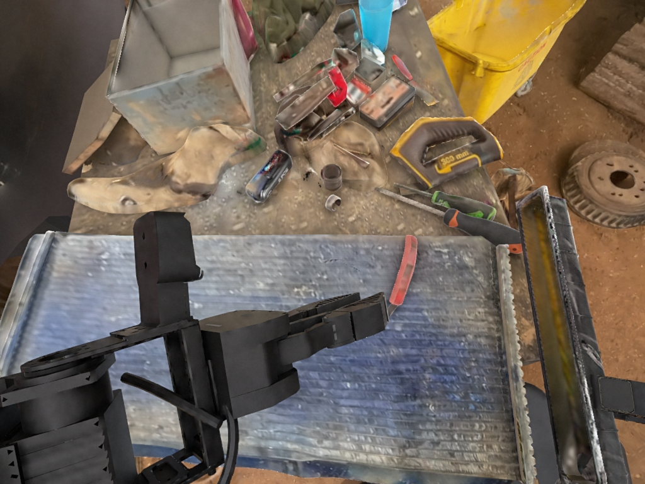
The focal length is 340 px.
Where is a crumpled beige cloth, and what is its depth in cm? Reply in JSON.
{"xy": [155, 193], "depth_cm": 63.8}
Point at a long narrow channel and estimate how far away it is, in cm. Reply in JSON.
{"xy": [550, 232], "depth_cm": 34.4}
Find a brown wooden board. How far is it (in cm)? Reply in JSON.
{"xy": [95, 123], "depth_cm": 66.6}
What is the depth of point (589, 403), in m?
0.286
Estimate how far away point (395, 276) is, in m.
0.489
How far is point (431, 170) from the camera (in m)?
0.579
